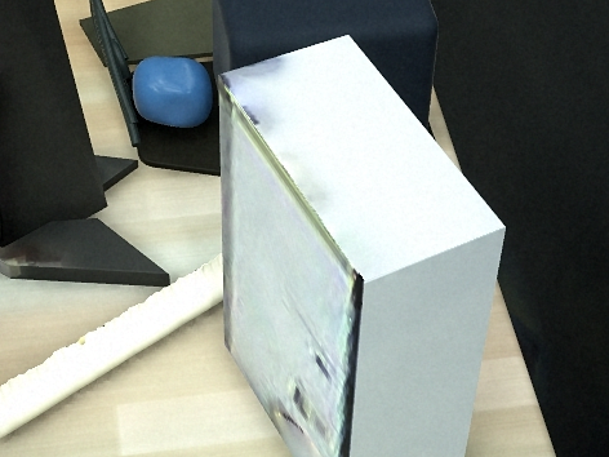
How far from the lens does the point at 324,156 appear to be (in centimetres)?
53.5

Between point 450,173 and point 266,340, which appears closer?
point 450,173

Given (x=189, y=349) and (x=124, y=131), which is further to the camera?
(x=124, y=131)

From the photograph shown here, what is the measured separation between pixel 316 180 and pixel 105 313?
199 millimetres

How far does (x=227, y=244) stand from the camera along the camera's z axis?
2.043 ft

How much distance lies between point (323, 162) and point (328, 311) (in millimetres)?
53

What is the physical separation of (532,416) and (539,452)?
0.019 meters

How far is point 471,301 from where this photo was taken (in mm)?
535

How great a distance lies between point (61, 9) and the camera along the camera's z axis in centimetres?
84.0

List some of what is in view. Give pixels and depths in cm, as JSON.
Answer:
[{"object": "cream strip", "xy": [17, 398], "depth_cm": 64.1}, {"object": "black stand", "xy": [27, 147], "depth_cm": 67.8}, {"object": "white box", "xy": [413, 251], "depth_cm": 50.5}]

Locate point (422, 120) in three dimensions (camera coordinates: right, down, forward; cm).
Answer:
(5.8, -5.3, 75.0)

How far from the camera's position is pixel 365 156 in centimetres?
53.5

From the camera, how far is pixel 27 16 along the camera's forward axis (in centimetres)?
63.7

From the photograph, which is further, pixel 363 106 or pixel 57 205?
pixel 57 205

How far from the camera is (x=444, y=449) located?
1.971ft

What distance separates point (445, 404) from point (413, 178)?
9.9cm

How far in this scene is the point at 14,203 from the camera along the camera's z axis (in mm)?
692

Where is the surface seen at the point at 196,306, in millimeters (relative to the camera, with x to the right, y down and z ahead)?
(-49, 35, 684)
